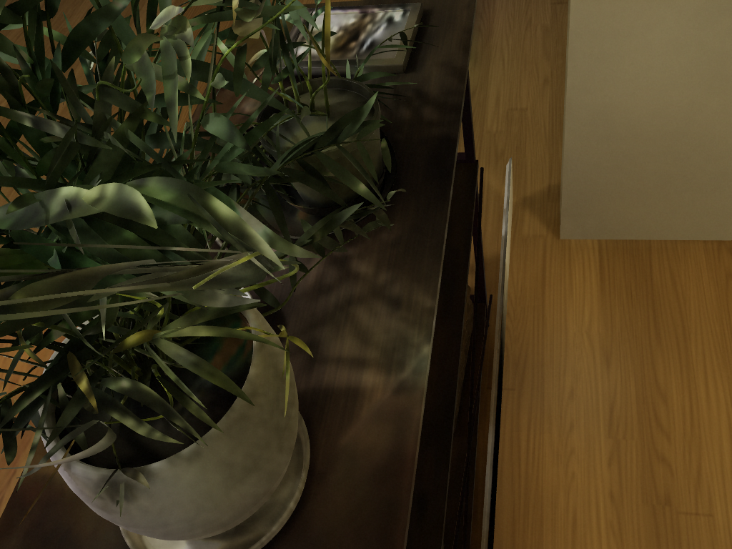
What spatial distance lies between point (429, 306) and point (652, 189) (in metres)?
1.051

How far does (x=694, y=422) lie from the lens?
4.643 feet

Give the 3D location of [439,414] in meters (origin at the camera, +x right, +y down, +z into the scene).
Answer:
(0.095, 0.181, 0.976)

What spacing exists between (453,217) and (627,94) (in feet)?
1.610

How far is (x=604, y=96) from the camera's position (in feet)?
4.707

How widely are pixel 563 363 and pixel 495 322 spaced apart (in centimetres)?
17.4

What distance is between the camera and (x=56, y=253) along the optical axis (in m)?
0.320

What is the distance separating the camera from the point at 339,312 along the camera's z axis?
731 millimetres

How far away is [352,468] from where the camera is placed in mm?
622

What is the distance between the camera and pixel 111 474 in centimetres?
45.3

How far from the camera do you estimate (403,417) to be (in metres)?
0.644

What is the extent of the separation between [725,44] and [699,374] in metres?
0.619

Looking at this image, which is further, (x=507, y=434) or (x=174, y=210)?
(x=507, y=434)

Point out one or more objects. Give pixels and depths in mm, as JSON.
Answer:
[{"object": "green plant", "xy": [204, 389], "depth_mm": 521}]

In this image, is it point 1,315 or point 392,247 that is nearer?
point 1,315

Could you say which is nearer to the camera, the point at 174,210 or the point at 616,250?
the point at 174,210

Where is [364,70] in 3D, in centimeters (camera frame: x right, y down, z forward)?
(-0.2, -26.3, 97.2)

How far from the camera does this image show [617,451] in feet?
4.604
